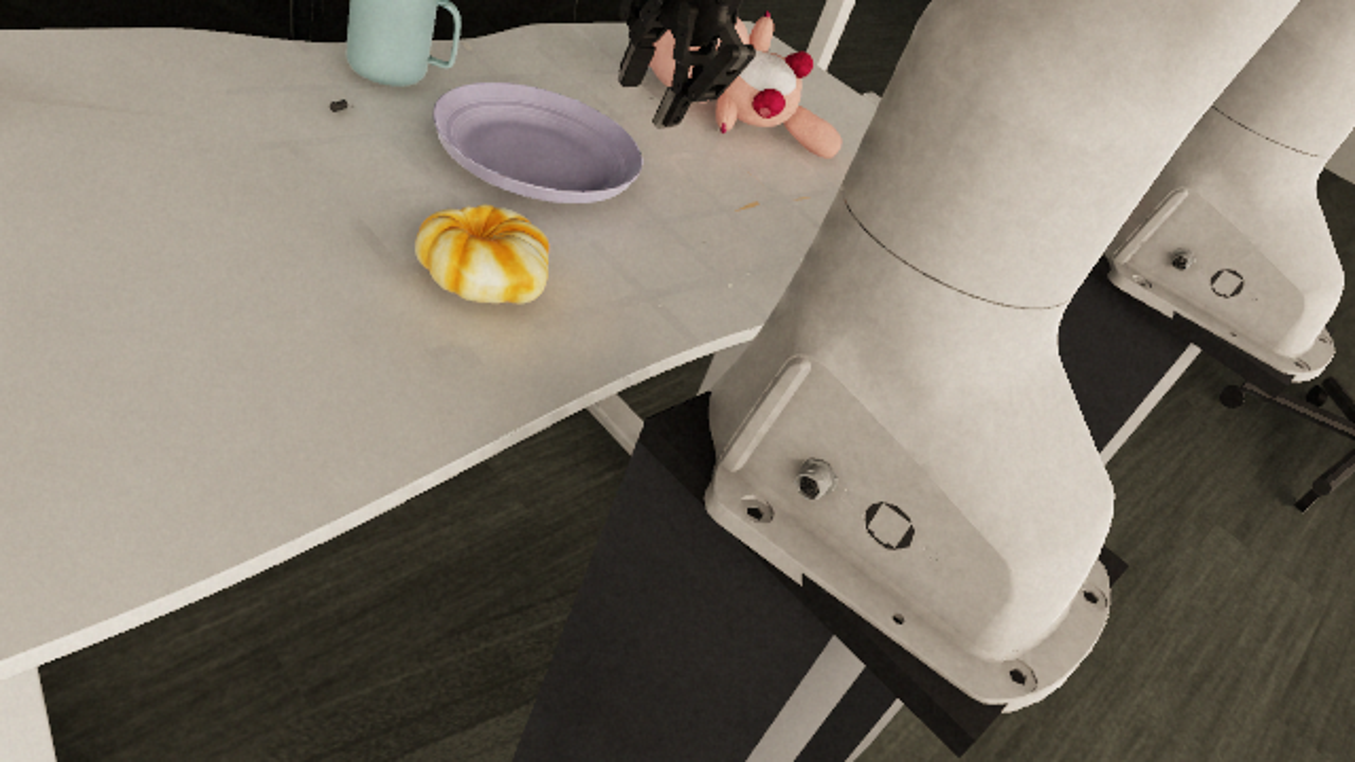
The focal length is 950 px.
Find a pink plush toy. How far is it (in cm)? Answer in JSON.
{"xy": [775, 102], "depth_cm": 103.1}
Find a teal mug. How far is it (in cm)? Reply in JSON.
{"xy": [399, 43], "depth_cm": 87.7}
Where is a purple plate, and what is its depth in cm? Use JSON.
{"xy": [507, 123], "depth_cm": 91.7}
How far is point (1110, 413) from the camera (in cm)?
83.2
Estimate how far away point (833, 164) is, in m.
1.10
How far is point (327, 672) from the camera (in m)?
1.19
